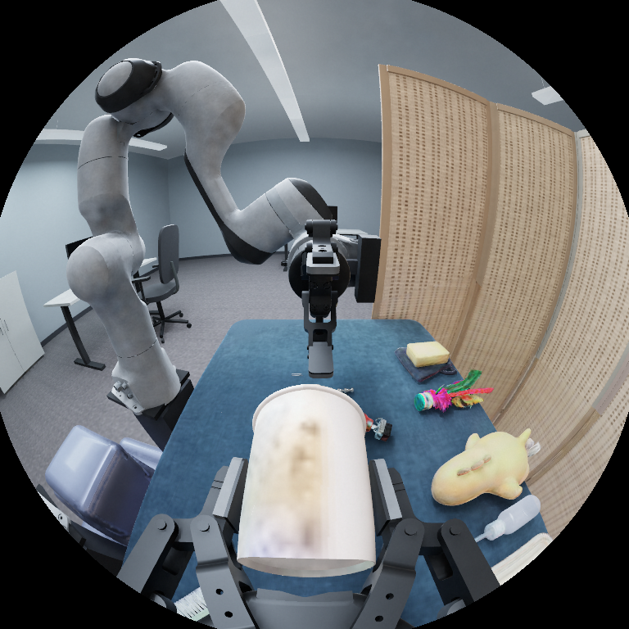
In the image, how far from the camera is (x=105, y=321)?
0.30 m

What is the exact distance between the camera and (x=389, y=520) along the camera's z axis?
6.0cm

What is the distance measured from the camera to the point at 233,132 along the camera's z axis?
0.887 ft

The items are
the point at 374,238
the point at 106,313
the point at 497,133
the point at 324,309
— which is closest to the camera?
the point at 324,309

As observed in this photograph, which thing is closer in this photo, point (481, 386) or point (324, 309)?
point (324, 309)

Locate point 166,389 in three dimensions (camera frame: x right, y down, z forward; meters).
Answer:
(-0.342, 0.173, 0.428)

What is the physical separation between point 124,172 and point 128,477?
0.63 m

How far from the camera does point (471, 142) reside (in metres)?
0.53

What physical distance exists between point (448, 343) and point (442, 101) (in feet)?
3.40

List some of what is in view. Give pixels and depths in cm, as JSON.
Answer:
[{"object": "white paper cup", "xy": [286, 495], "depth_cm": 6.0}, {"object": "yellow sponge", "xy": [424, 350], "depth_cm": 55.6}, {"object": "colourful feather shuttlecock", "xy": [438, 397], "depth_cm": 42.8}, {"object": "yellow plush toy", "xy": [491, 472], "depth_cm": 21.0}, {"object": "dark grey slab", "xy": [428, 373], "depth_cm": 52.3}]

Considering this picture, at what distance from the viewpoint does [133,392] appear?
0.37 m

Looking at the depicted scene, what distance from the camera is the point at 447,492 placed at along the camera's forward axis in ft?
0.70

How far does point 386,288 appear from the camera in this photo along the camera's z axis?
79.3 cm

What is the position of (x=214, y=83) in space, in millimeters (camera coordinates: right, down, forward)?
(-152, -354, 191)

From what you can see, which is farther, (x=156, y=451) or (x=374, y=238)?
(x=156, y=451)

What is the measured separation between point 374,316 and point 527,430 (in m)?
0.65

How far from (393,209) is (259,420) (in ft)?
2.45

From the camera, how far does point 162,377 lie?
421 mm
